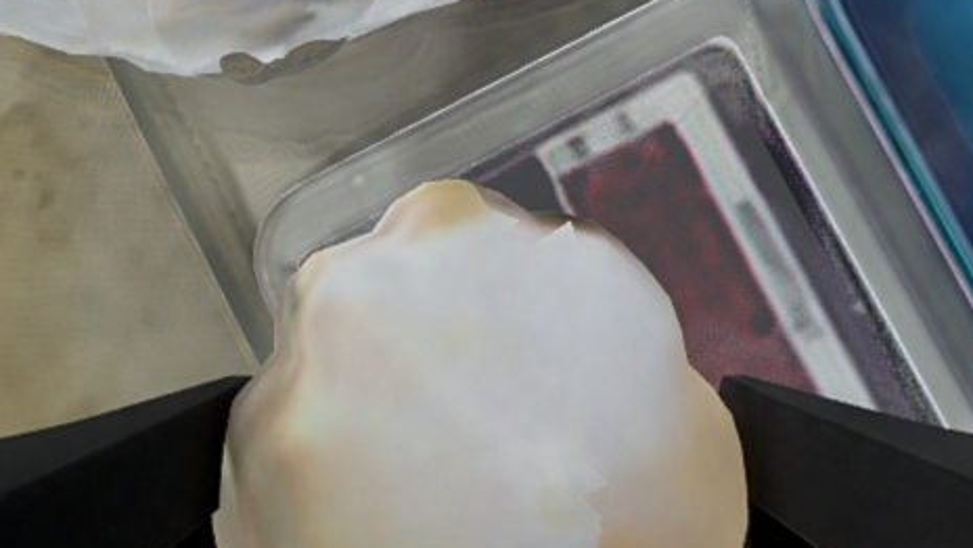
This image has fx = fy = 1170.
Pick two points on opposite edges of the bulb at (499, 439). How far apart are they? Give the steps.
Real size ≈ 4.4 cm
Edges: (225, 439), (738, 439)
Apparent size = 738 - 225 = 513 px
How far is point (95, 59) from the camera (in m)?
0.245
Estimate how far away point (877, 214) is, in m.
0.212
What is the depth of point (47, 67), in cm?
24.2
